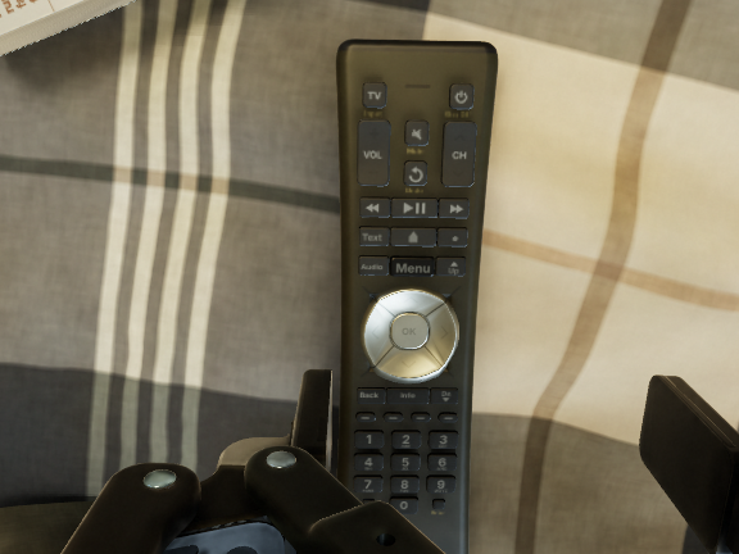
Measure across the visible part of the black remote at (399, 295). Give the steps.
Actual span ≈ 4.6 cm
Edge pixels: (341, 294), (478, 297)
Span in the image = √((478 − 341)² + (297 − 294)²) = 137 px
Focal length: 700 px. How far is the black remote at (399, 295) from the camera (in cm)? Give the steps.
Depth = focal length × actual span / span in the image = 700 × 4.6 / 137 = 23.5 cm
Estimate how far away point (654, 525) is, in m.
0.295
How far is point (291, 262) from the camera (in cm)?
25.8
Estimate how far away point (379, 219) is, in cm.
22.7
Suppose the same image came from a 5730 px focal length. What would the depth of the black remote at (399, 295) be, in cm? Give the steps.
Depth = focal length × actual span / span in the image = 5730 × 4.6 / 137 = 192.4 cm
